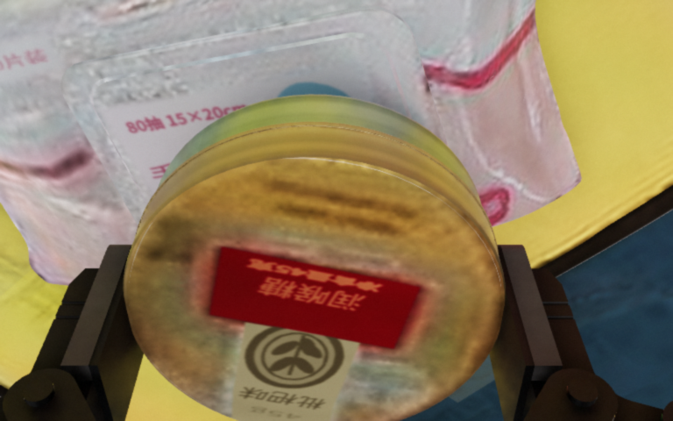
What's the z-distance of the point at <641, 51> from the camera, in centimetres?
20.0cm
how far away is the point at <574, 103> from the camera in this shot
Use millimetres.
210mm
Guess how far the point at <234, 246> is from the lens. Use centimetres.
13.8cm
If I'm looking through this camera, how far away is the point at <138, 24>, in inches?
6.6in
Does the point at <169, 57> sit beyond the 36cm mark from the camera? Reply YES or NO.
NO
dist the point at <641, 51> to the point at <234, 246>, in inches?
5.2in
